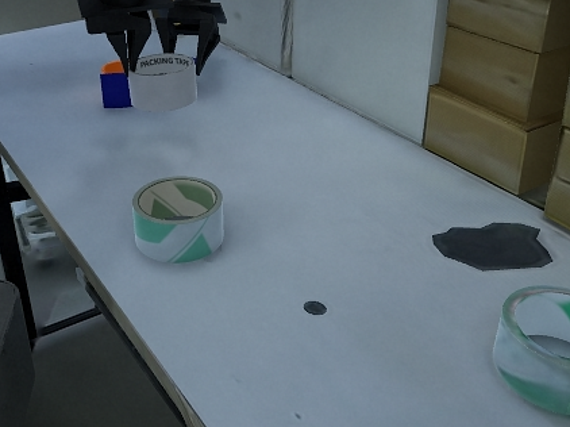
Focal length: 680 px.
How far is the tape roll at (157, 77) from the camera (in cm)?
82.4
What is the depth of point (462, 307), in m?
0.60
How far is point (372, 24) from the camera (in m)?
0.90
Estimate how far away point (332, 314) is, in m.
0.59
